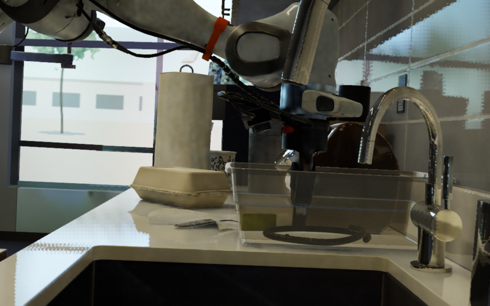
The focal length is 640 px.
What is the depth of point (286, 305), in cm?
90.4
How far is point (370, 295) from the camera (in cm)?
90.8
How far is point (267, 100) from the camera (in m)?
1.201
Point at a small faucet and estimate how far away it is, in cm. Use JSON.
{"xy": [435, 221], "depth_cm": 77.3}
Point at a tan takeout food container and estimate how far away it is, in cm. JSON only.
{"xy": [187, 182], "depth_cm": 137.3}
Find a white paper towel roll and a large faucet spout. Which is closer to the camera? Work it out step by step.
White paper towel roll: at (193, 133), depth ≈ 168.3 cm
Large faucet spout: at (312, 9), depth ≈ 62.3 cm
Compare the depths: 62.3 < 168.3
Closer: large faucet spout
